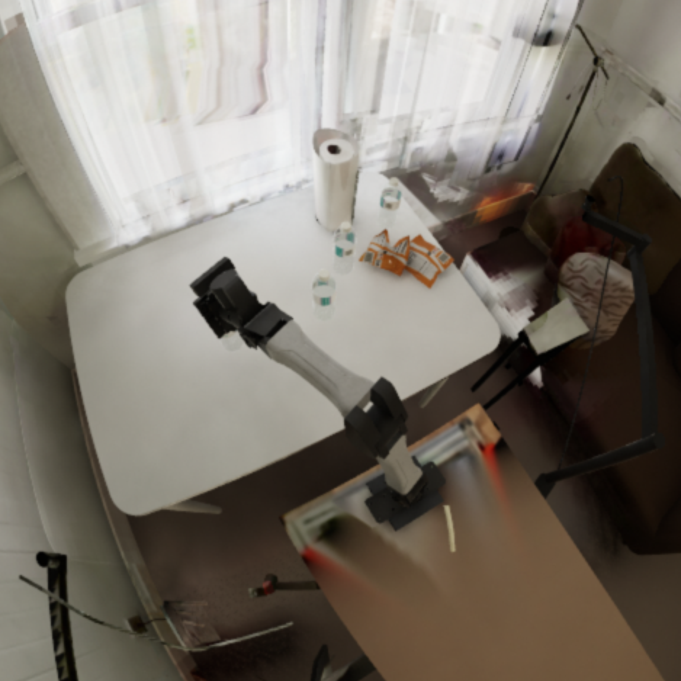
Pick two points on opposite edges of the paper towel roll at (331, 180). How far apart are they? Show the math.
Actual span ≈ 12.0 cm
Opposite edges: (314, 180), (355, 180)
Span in the image = 355 - 314 = 41 px
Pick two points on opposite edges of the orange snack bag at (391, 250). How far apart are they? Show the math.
Actual span ≈ 12.1 cm
Opposite edges: (370, 242), (407, 257)
Span in the image = √((407 - 370)² + (257 - 242)²) = 40 px
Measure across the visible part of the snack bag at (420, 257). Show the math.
Actual span ≈ 12.1 cm
Opposite edges: (409, 249), (440, 272)
Span in the image = √((440 - 409)² + (272 - 249)²) = 39 px
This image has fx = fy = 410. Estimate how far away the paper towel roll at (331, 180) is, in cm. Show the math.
Distance from the camera = focal length · actual span / span in the image = 410 · 12.0 / 41 = 120.0 cm
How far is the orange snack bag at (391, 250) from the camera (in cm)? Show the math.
Distance from the camera = focal length · actual span / span in the image = 410 · 12.1 / 40 = 124.0 cm
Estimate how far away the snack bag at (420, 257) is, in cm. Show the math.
Distance from the camera = focal length · actual span / span in the image = 410 · 12.1 / 39 = 127.2 cm
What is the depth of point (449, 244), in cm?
235.8
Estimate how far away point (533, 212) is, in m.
1.865
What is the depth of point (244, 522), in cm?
145.6
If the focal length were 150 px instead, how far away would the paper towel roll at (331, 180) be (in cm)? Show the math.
Distance from the camera = focal length · actual span / span in the image = 150 · 12.0 / 41 = 43.9 cm
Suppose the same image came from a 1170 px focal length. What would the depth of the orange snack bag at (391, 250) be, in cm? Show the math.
Distance from the camera = focal length · actual span / span in the image = 1170 · 12.1 / 40 = 353.9 cm
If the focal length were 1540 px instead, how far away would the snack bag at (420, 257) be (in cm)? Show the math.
Distance from the camera = focal length · actual span / span in the image = 1540 · 12.1 / 39 = 477.8 cm
